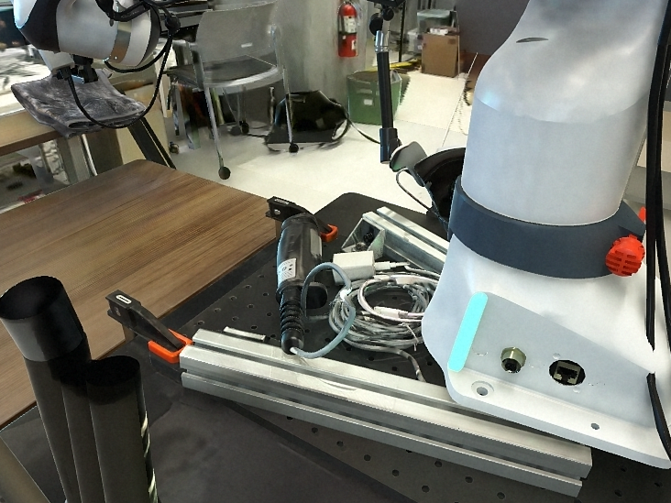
What depth does the camera see the surface at (x=566, y=321) at?
A: 91 cm
B: 35 cm
C: 57 cm
B
Checking: how far is the surface at (x=486, y=457) from my camera right now?
A: 9 cm
B: 40 cm
C: 19 cm
B
Is it the case that the surface at (x=455, y=162) is closer to the camera than the surface at (x=476, y=405)?
A: No
B: Yes
A
Depth check: which is nearer the camera, the surface at (x=253, y=49) or the surface at (x=118, y=185)?
A: the surface at (x=253, y=49)
B: the surface at (x=118, y=185)
B
Range to the surface at (x=539, y=486)?
A: 40 cm
B: 14 cm
C: 66 cm
D: 24 cm
A
